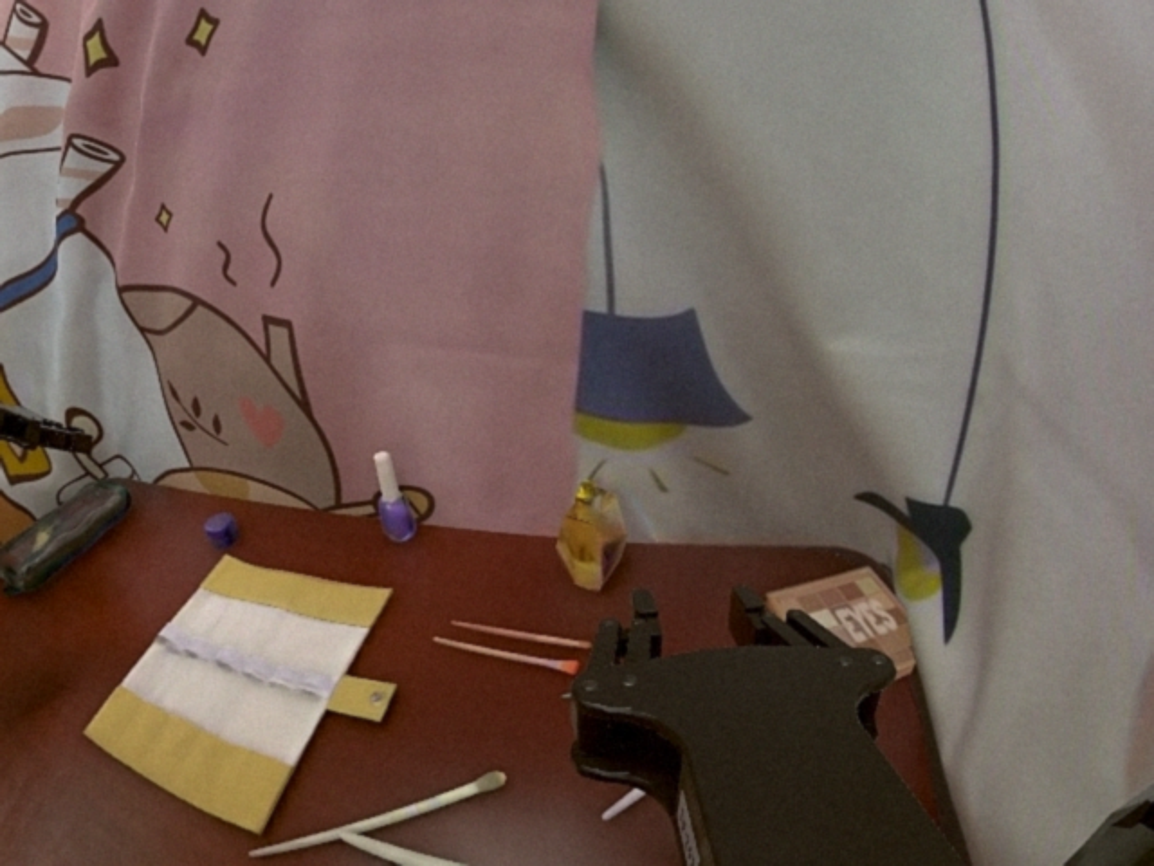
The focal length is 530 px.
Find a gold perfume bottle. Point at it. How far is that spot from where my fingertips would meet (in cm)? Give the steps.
Where the fingertips would meet: pixel (691, 610), depth ≈ 19.0 cm
Gold perfume bottle: pixel (604, 538), depth ≈ 38.3 cm
Forward = object depth - fingertip depth = 38.3 - 19.0 = 19.3 cm
Right of the fingertips ≈ -2.3 cm
Down from the fingertips ≈ 1.0 cm
Total distance = √(forward² + right² + down²) = √(19.3² + (-2.3)² + 1.0²) = 19.5 cm
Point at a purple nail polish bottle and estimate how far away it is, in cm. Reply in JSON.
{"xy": [392, 513], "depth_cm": 44.4}
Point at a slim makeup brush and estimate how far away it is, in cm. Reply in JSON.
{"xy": [460, 792], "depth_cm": 24.1}
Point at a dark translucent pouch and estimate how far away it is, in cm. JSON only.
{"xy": [18, 571], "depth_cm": 32.7}
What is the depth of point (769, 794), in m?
0.078
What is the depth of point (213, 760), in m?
0.235
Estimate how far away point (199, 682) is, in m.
0.290
